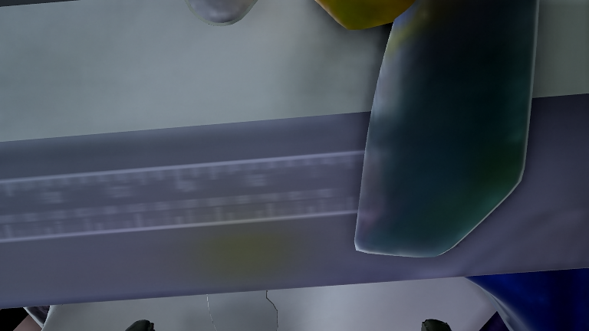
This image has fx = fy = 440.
Which one is farther, camera-wise: pixel (330,206) or the dark teal cloth at (459,67)?
Pixel (330,206).
Estimate, in the real 3D scene, the distance from pixel (395,323) to the dark teal cloth at (459,67).
351 millimetres.
Give the depth of pixel (293,25) relative to the camera.
146 millimetres.
Tell me the distance between the camera and pixel (210,182).
161 millimetres.
Tell me how far into the scene pixel (132,7) sits, measured from the camera.
144 millimetres.
From where this photo was taken, how far away is pixel (584,296)?
328 millimetres.
How far into the scene is pixel (395,323), counting from the camera?
432 millimetres.
